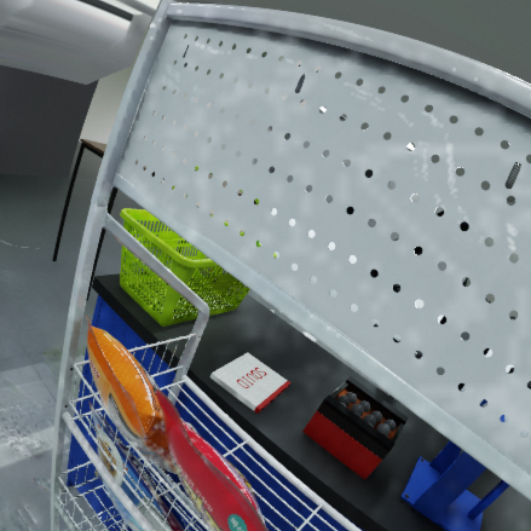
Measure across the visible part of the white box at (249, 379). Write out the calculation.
Real size ≈ 11.8 cm
Edges: (228, 363), (274, 399)
Apparent size = √((274 - 228)² + (399 - 363)²) = 58 px
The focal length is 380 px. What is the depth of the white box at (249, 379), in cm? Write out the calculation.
Distance from the camera = focal length · real size / apparent size = 380 · 11.8 / 58 = 77.3 cm
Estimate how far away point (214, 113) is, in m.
0.272
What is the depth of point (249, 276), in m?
0.266
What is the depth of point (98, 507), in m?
1.076
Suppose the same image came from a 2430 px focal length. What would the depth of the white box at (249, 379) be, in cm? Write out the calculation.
Distance from the camera = focal length · real size / apparent size = 2430 · 11.8 / 58 = 494.4 cm
